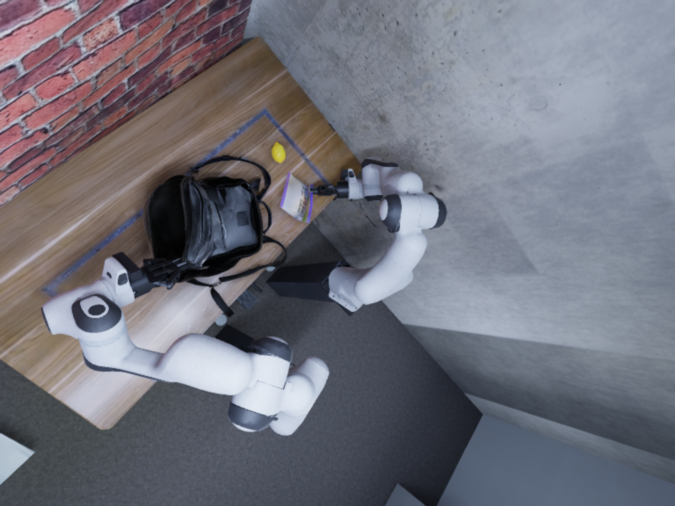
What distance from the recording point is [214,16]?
118.3 cm

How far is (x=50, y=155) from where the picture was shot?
3.422 feet

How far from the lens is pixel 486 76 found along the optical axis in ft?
3.481

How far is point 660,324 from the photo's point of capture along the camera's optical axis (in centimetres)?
131.5

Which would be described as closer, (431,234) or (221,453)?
(431,234)

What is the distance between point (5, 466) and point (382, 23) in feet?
7.838

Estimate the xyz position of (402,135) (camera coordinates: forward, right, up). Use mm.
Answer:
(1432, 266, 483)

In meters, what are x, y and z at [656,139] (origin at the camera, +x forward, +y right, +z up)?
(0.907, 0.833, 0.297)

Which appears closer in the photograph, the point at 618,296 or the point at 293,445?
the point at 618,296

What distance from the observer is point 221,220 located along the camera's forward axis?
1.317 meters

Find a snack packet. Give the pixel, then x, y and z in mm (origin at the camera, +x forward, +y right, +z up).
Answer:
[297, 207], at (1482, -170, 193)

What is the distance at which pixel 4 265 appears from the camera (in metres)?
1.071

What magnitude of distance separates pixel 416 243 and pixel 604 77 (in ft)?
2.072

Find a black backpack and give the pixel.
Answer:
(173, 214)

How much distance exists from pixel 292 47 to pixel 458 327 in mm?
1883

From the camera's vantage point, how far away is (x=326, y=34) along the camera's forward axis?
130.6 centimetres

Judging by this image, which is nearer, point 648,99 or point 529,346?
point 648,99

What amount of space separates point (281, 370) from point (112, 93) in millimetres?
953

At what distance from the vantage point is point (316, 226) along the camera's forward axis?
253.5cm
